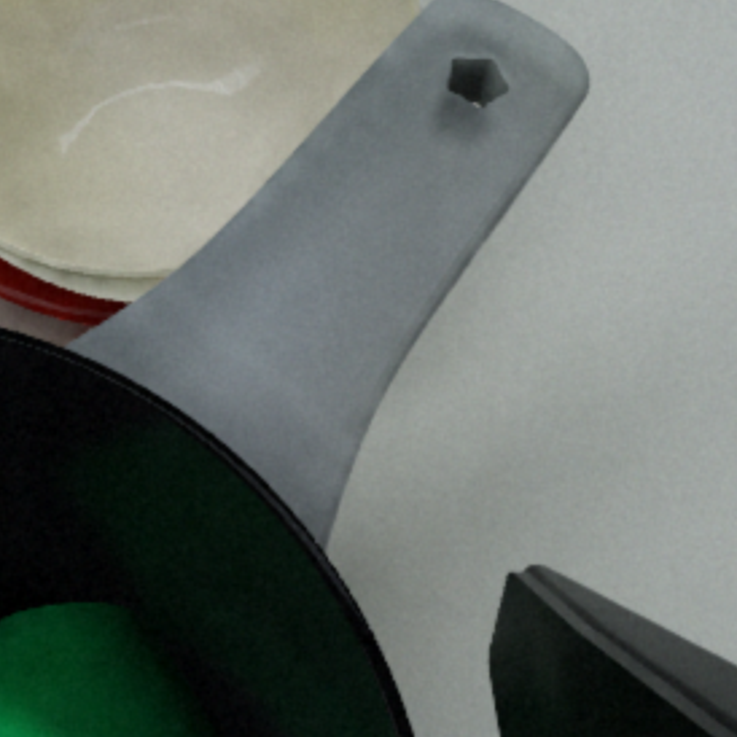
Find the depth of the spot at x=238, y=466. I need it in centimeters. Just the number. 14.9
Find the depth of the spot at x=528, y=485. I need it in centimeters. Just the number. 24.0
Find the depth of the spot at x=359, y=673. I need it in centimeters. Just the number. 14.6
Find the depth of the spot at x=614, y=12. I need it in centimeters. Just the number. 27.8
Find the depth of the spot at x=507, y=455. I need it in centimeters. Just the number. 24.2
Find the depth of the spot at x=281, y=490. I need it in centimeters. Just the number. 15.6
